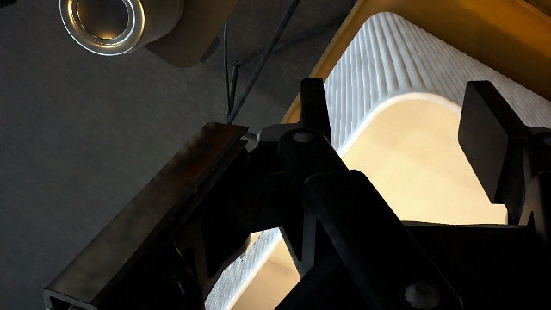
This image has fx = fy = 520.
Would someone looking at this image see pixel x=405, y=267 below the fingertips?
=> Yes.
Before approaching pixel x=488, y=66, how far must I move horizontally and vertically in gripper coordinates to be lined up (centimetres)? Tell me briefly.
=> Move 12.0 centimetres to the right and 7.9 centimetres down.
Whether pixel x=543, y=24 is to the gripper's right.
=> Yes
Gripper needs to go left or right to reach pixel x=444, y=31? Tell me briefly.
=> That's right.
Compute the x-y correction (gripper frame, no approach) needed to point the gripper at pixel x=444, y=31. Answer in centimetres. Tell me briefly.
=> It's 8.2 centimetres to the right and 5.2 centimetres down.
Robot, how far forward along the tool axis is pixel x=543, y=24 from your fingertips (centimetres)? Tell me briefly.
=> About 23.3 centimetres.
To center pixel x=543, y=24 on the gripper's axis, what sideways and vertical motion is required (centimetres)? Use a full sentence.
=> It's 15.2 centimetres to the right and 4.4 centimetres down in the gripper's frame.
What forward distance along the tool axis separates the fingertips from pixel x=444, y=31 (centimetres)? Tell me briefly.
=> About 23.7 centimetres.
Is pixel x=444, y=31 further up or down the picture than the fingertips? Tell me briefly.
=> Pixel x=444, y=31 is further up in the picture.
